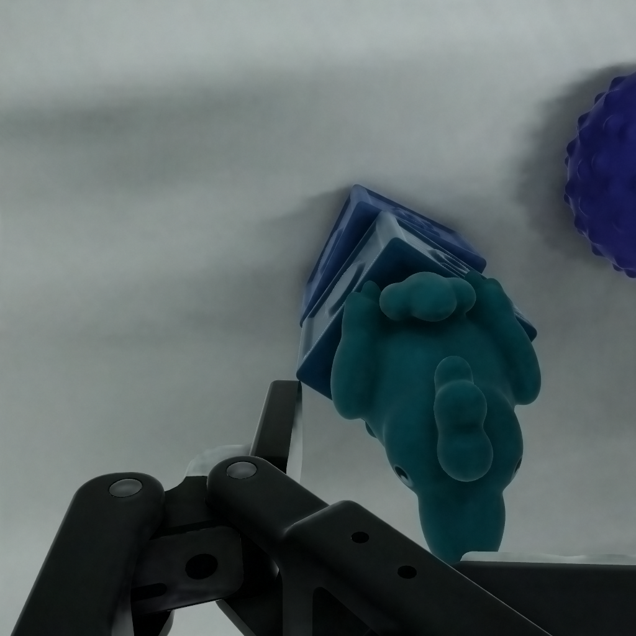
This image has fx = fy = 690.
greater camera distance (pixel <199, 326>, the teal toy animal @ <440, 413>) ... Pixel <199, 326>
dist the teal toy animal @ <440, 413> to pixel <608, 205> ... 136 mm
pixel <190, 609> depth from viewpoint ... 373 mm
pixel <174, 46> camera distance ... 283 mm
